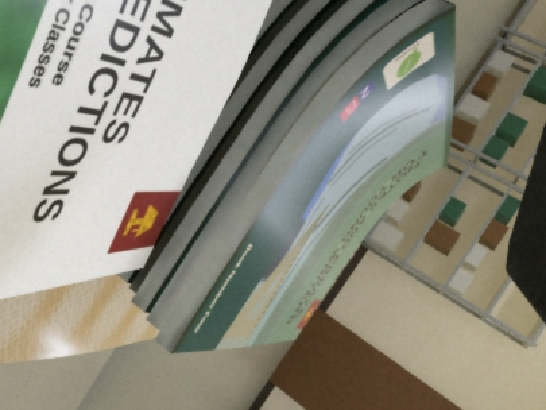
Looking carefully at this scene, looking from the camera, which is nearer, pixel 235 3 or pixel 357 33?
pixel 235 3

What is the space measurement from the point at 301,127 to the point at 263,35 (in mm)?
63

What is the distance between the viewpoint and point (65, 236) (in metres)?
0.205

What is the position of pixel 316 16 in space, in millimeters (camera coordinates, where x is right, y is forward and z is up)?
(22, 287, 96)

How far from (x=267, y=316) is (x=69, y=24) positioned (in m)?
0.262

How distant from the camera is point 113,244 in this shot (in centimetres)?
23.6

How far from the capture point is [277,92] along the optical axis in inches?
10.75

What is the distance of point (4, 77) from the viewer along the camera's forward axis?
145 millimetres

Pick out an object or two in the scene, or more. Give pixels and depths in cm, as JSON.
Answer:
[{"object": "schoolbook", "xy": [278, 53], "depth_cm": 28.6}, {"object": "green textbook", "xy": [254, 259], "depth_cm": 29.4}]

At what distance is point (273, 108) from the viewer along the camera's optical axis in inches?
10.70

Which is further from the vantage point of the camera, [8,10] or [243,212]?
[243,212]

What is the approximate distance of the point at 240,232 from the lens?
0.877ft

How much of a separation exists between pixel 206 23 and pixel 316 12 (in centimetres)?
9.7

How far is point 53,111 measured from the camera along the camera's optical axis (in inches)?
6.55

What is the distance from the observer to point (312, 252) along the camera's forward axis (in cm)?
38.5

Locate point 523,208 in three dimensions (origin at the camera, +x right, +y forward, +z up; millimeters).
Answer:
(36, 82, 0)

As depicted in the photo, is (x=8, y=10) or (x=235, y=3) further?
(x=235, y=3)

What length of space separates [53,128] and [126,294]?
559mm
